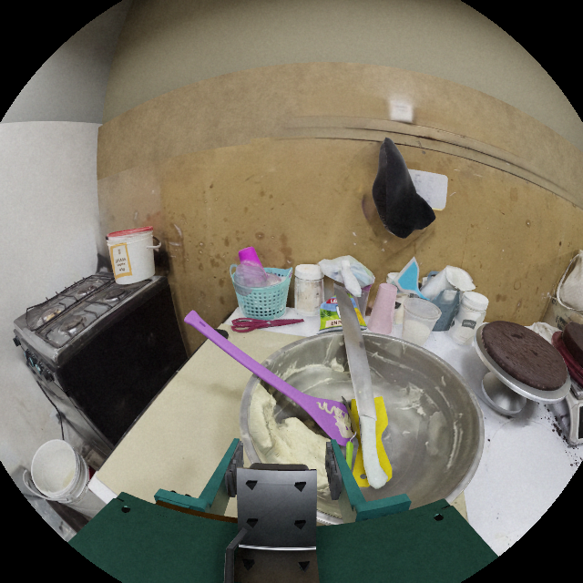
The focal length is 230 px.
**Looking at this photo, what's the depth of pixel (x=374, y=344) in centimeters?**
About 42.2 centimetres

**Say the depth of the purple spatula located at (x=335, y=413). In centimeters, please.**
About 35.1 centimetres

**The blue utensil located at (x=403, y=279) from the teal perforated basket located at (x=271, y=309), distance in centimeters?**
About 40.0 centimetres

